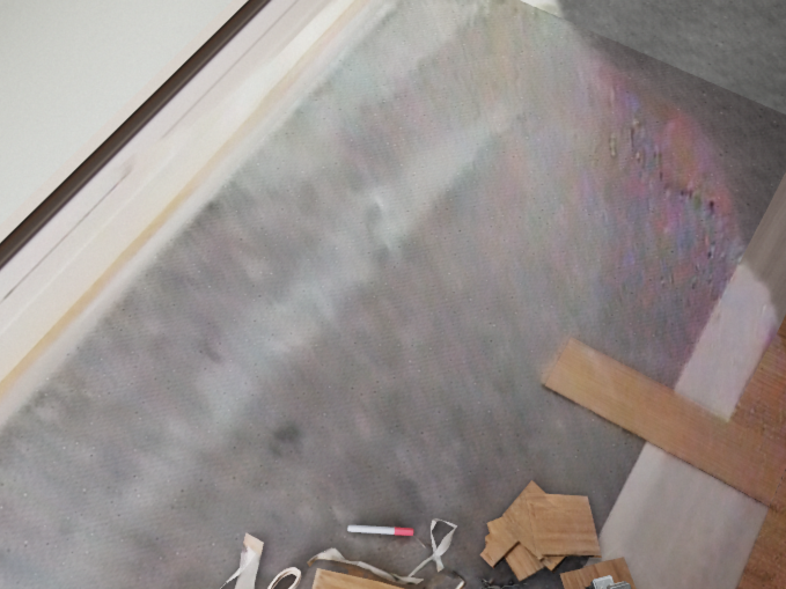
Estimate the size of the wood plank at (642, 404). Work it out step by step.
Actual size ~ 58.3 cm
Edge pixels: (559, 360), (780, 478)
Size in the image = sqrt((780 - 559)**2 + (478 - 360)**2) = 251 px
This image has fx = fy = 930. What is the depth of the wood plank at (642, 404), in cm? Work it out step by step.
Depth = focal length * actual size / size in the image = 930 * 58.3 / 251 = 216.0 cm
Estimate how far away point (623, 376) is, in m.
2.319
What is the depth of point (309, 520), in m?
2.116
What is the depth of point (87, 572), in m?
2.043
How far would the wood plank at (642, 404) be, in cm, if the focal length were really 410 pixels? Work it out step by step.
Depth = focal length * actual size / size in the image = 410 * 58.3 / 251 = 95.2 cm
